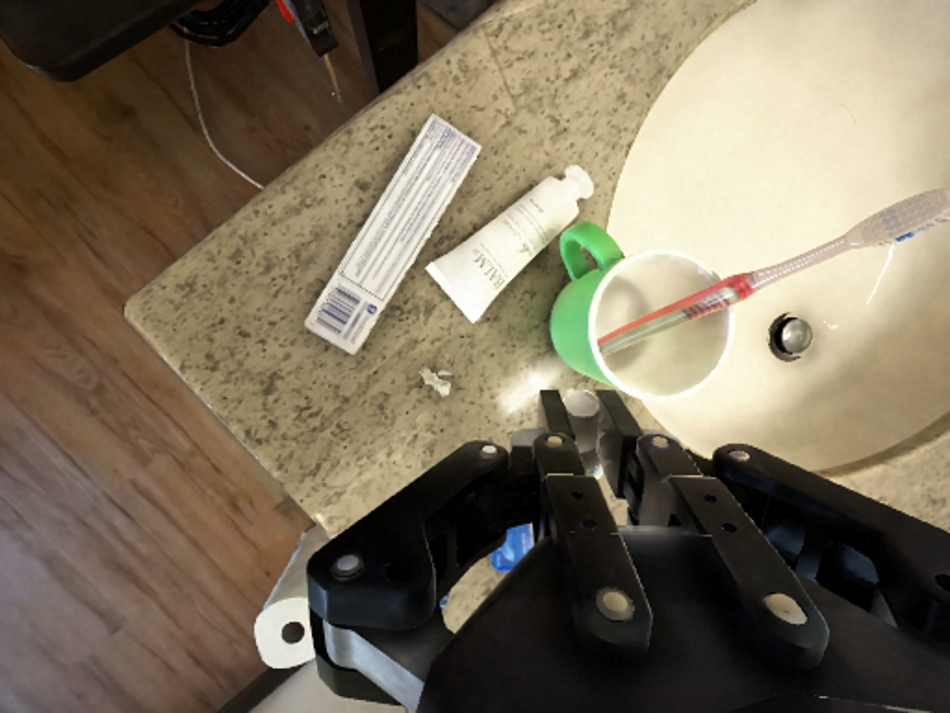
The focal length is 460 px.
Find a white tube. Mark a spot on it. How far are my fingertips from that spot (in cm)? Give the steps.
Where the fingertips would meet: at (575, 414), depth ≈ 17.1 cm
White tube: at (490, 272), depth ≈ 27.9 cm
Forward = object depth − fingertip depth = 27.9 − 17.1 = 10.8 cm
Right of the fingertips ≈ -2.8 cm
Down from the fingertips ≈ -7.3 cm
Straight-line distance = √(forward² + right² + down²) = √(10.8² + (-2.8)² + (-7.3)²) = 13.3 cm
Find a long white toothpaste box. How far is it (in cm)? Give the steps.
Pixel: (359, 299)
Opposite edges: (328, 341), (457, 130)
Apparent span = √((457 − 328)² + (341 − 130)²) = 247 px
Physical span ≈ 14.2 cm
Distance from the camera = focal length × physical span ÷ apparent span = 460 × 14.2 ÷ 247 = 26.4 cm
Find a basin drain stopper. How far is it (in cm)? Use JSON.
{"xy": [785, 337], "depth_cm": 48.2}
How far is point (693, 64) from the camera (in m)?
0.376
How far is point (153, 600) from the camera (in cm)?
112.8
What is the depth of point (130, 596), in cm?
112.1
